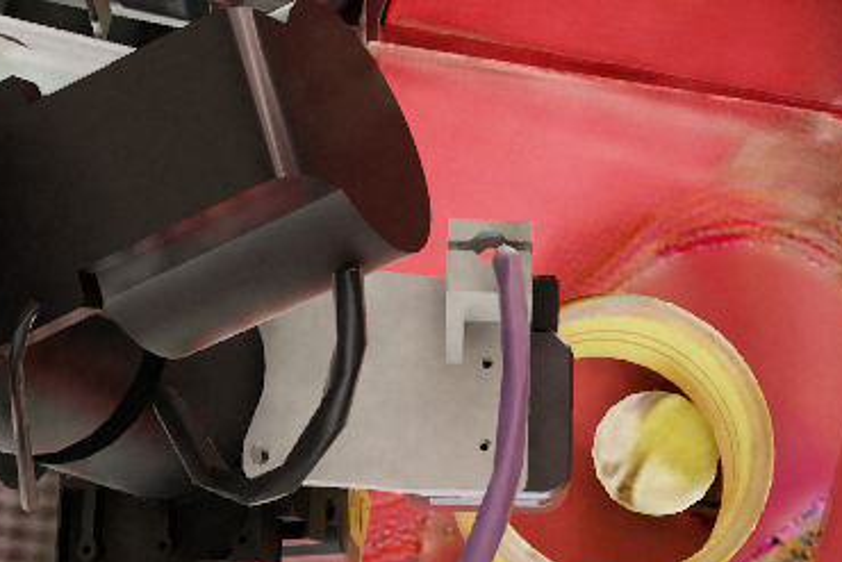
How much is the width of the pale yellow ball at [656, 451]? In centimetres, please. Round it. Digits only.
4
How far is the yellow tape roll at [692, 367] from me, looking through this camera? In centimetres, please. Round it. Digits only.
67
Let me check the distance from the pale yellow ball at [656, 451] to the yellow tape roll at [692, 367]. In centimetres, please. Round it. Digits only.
3
